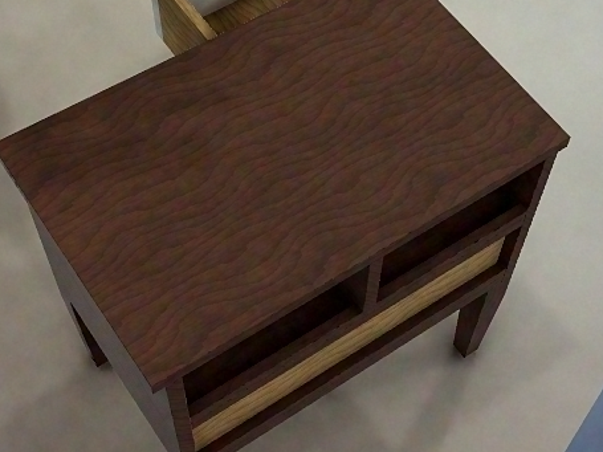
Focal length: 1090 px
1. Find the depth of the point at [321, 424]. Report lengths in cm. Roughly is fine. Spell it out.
Sixty-nine centimetres
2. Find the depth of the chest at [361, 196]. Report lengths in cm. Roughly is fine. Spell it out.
Fifty centimetres
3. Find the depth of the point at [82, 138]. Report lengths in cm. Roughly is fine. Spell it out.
Fifty-one centimetres
